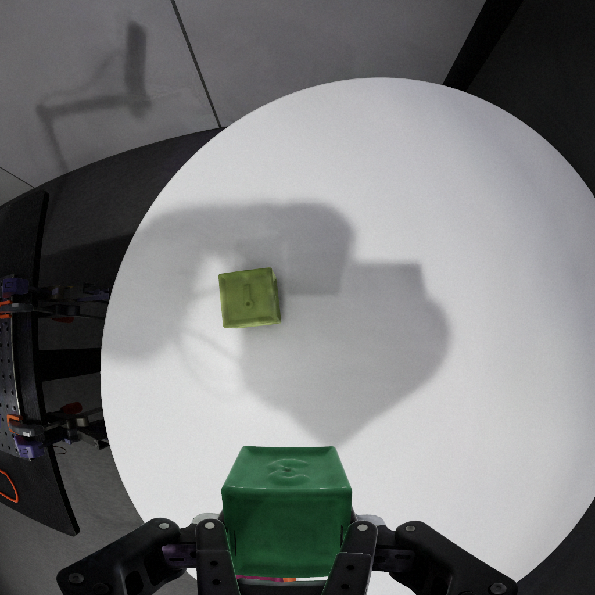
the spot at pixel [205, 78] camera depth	845 mm.
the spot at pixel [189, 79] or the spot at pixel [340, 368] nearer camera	The spot at pixel [340, 368].
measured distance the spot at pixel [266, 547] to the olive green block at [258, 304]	213 mm.
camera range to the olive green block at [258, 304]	281 mm.
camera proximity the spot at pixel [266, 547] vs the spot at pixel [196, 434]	The spot at pixel [266, 547].
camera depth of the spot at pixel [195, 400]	320 mm.
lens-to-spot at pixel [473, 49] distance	691 mm.
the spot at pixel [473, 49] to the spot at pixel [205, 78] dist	1043 mm.
